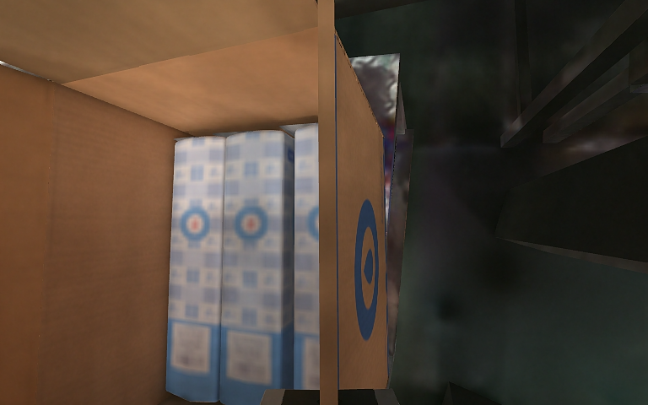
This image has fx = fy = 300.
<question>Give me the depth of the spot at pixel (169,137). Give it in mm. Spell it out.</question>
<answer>Four hundred twenty-eight millimetres.</answer>
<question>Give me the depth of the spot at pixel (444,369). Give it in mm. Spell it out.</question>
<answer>Eight hundred ninety-two millimetres.</answer>
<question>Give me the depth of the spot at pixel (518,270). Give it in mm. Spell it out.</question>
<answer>Eight hundred fifty-two millimetres.</answer>
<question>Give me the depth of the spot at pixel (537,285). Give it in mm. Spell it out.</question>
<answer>Eight hundred thirty-six millimetres.</answer>
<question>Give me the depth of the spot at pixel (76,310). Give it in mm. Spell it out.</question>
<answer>Three hundred eight millimetres.</answer>
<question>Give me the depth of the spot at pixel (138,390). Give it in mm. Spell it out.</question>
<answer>Three hundred seventy-two millimetres.</answer>
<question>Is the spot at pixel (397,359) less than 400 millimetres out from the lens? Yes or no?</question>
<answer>No.</answer>
